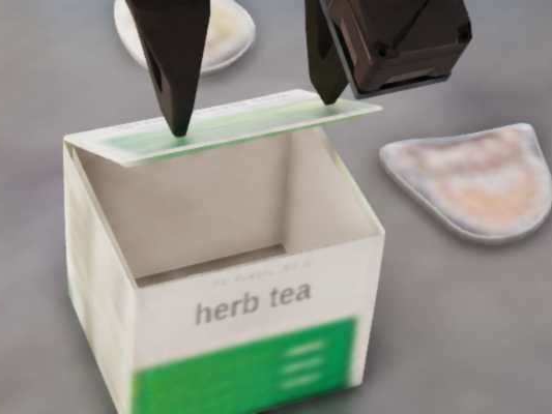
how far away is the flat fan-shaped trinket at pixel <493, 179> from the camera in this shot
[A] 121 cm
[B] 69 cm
B
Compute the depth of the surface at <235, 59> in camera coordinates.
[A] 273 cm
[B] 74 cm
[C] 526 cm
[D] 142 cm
B
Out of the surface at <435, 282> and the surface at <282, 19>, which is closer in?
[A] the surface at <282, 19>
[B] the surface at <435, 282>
B
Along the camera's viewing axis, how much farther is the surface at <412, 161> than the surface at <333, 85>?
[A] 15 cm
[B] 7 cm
A
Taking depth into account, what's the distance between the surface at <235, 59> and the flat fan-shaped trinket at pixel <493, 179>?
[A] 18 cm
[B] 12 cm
B
